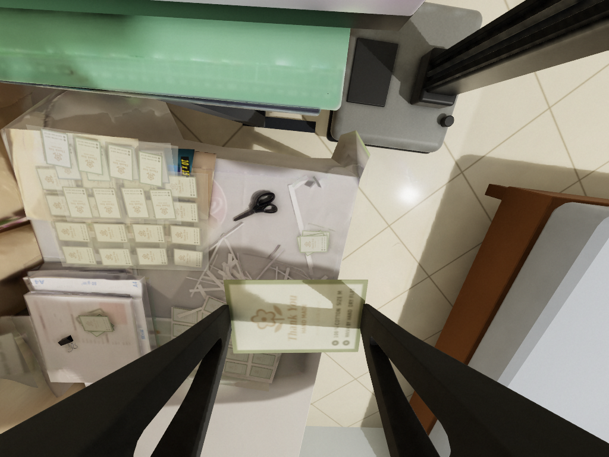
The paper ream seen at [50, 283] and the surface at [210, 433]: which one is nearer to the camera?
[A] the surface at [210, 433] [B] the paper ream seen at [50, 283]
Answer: [B]
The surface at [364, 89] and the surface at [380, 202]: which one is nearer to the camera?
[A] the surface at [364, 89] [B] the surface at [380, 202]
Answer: [A]
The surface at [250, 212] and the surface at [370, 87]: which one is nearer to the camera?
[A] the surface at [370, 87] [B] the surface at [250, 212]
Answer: [B]
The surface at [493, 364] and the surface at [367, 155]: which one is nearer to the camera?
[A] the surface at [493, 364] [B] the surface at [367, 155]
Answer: [B]
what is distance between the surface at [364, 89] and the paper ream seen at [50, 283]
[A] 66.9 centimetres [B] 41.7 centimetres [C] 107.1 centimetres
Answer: [C]
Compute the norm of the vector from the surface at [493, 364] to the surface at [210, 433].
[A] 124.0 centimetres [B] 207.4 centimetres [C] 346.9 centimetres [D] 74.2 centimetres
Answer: [A]
